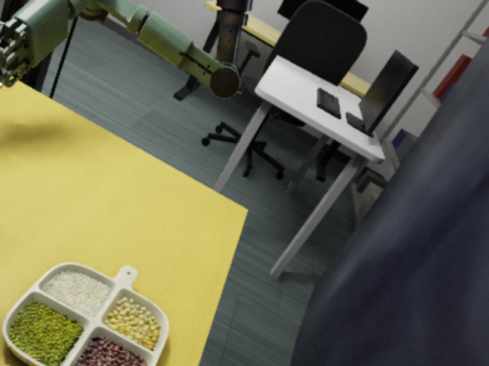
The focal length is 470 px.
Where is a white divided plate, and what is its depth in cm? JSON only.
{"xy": [97, 327], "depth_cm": 52.0}
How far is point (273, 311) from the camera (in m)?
2.062
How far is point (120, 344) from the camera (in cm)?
52.2
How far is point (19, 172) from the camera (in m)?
0.710
